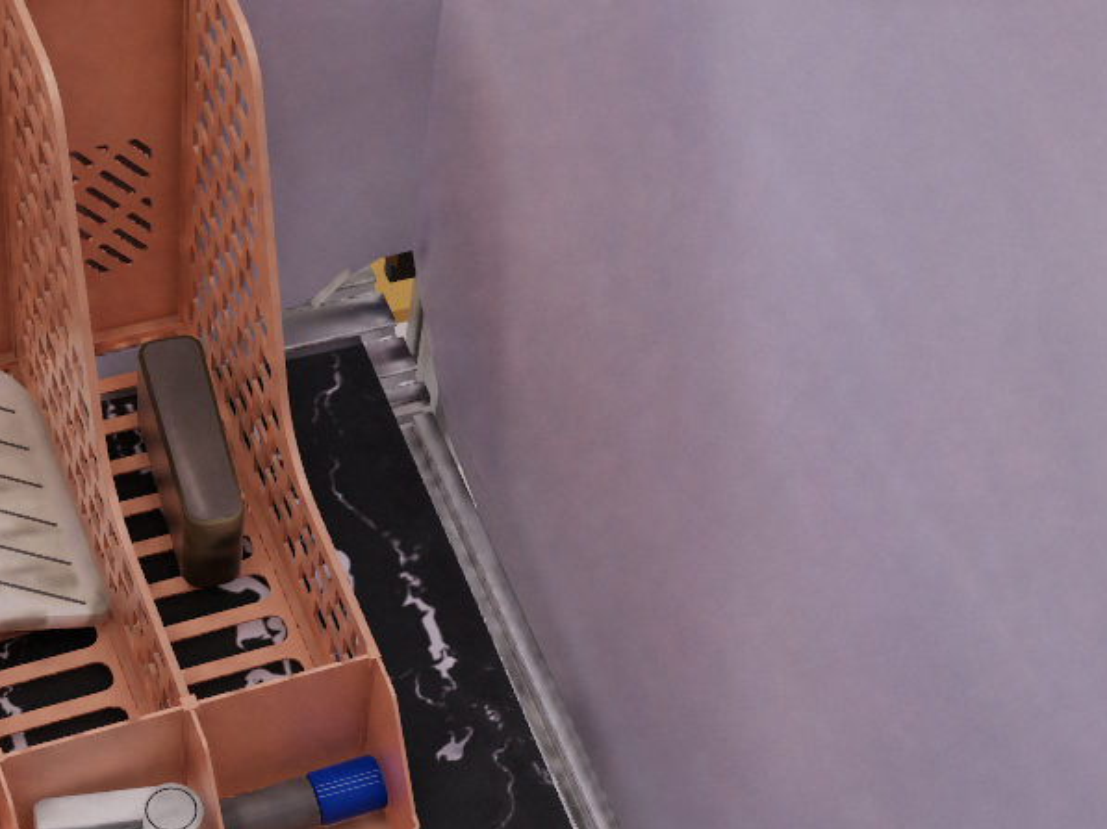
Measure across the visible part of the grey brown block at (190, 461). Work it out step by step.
Actual size ≈ 11.8 cm
Opposite edges: (158, 339), (223, 584)
Size in the image = √((223 - 158)² + (584 - 339)²) = 253 px
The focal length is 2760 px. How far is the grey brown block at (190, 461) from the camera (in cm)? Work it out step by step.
Depth = focal length × actual size / size in the image = 2760 × 11.8 / 253 = 128.7 cm
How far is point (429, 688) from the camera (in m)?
1.257
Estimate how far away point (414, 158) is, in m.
1.349
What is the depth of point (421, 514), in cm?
131.1
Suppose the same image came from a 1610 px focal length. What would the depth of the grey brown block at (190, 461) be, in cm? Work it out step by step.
Depth = focal length × actual size / size in the image = 1610 × 11.8 / 253 = 75.1 cm
